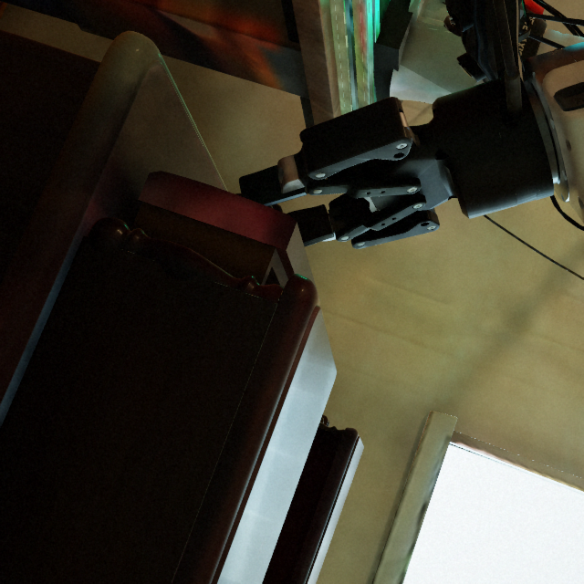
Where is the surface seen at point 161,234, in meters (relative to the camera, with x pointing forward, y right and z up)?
(0.484, -0.068, 0.030)

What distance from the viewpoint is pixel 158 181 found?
19.25 inches

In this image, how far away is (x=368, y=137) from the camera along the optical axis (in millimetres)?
496

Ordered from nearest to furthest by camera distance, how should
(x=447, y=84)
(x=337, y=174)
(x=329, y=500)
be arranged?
(x=337, y=174), (x=447, y=84), (x=329, y=500)

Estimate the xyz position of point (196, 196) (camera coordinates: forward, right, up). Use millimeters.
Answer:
(485, -50, 50)

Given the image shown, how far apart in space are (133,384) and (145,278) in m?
0.052

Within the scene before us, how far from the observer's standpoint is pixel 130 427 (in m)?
0.435

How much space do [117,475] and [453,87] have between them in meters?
0.710

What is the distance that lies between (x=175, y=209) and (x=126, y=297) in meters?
0.061

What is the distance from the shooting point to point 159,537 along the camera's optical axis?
422 millimetres

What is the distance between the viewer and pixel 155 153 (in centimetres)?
51.7

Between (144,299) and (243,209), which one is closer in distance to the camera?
(144,299)

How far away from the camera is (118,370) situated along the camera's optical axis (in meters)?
0.441

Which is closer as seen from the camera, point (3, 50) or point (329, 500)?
point (3, 50)

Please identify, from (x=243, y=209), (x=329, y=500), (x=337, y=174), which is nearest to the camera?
(x=243, y=209)

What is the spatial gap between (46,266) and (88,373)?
5.5cm

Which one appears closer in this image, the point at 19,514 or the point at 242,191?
the point at 19,514

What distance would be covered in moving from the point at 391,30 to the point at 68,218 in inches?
24.30

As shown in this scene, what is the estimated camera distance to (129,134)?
18.63 inches

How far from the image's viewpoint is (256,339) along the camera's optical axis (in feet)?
1.439

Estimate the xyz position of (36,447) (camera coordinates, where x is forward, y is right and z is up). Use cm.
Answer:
(43.7, -12.1, -7.4)

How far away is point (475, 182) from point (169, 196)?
172mm

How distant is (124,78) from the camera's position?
458 millimetres
